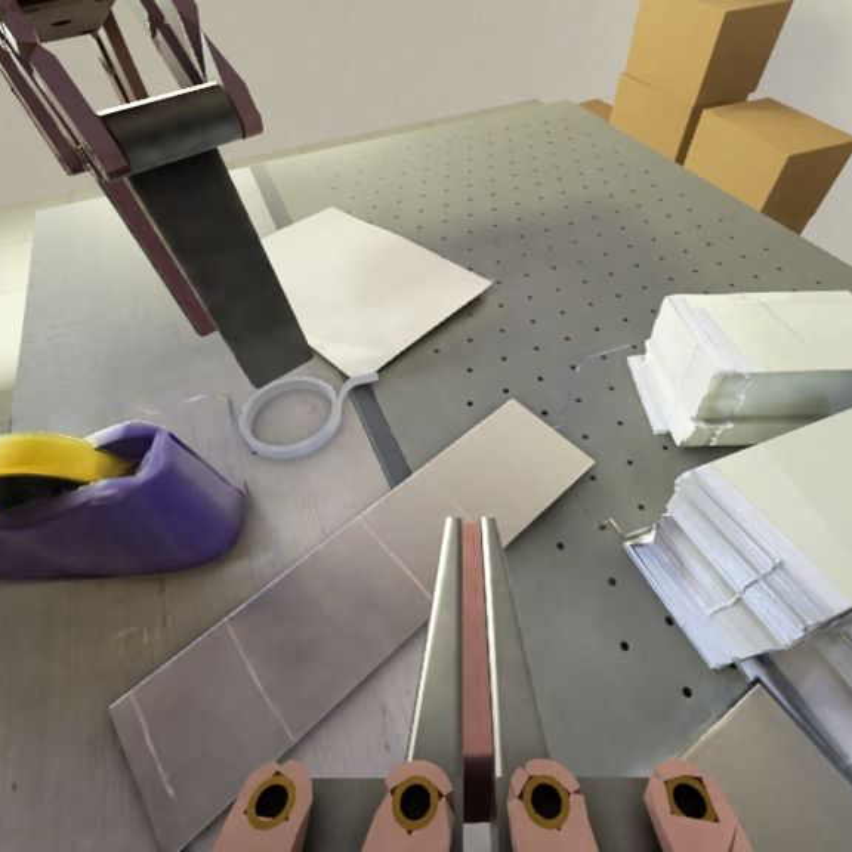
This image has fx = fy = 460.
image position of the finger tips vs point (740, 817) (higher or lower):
higher
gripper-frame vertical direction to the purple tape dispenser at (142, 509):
down
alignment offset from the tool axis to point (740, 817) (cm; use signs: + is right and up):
(15, -22)
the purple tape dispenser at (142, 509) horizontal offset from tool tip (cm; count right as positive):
-19
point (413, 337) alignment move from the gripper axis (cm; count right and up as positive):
(-5, -5)
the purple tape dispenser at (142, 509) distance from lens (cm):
28
